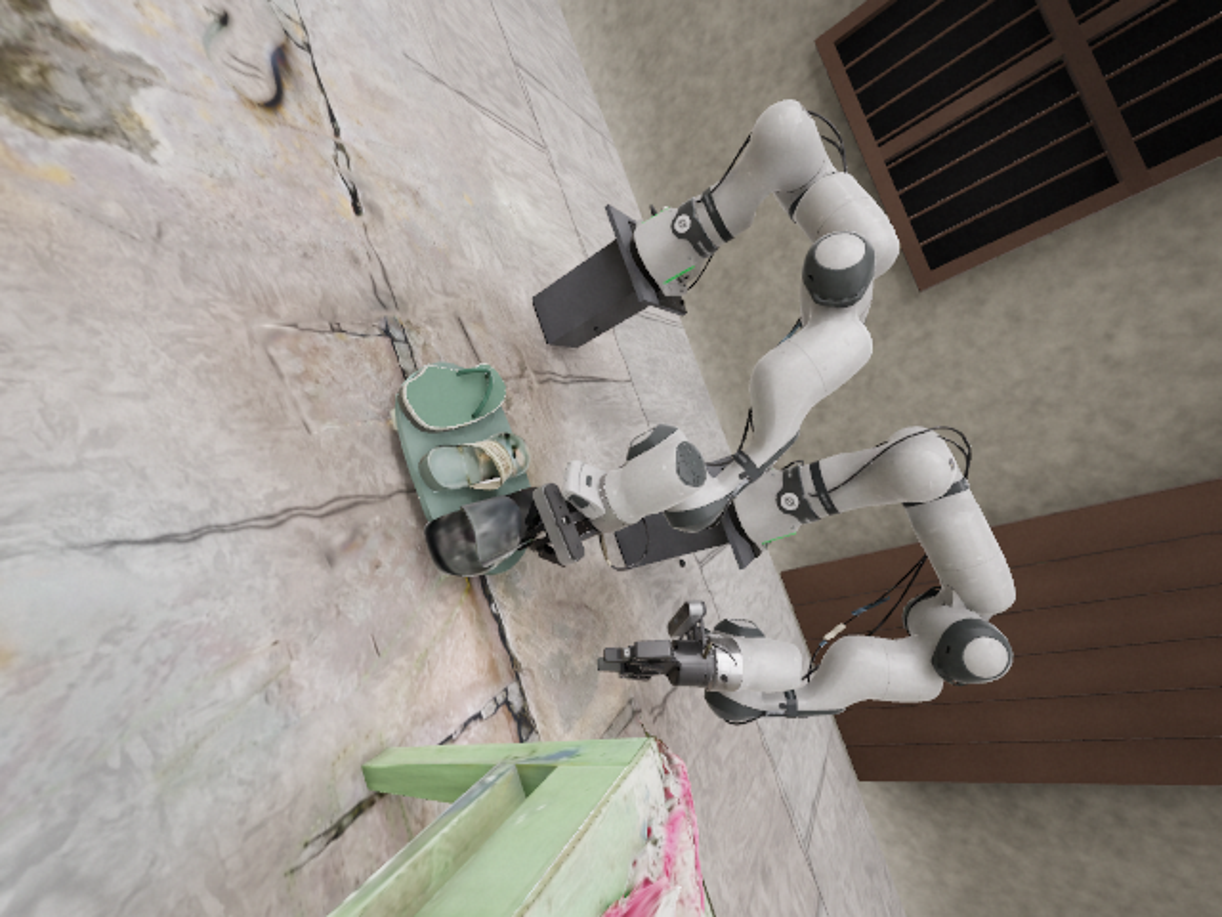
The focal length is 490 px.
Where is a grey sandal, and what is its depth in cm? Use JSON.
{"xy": [443, 476], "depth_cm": 79.2}
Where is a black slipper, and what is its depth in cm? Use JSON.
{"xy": [489, 522], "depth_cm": 78.6}
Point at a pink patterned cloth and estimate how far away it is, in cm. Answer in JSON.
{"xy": [655, 887], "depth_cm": 34.8}
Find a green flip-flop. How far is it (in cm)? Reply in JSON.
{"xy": [434, 390], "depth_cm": 84.2}
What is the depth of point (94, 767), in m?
0.457
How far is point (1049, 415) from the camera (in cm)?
161.3
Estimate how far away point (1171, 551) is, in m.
1.483
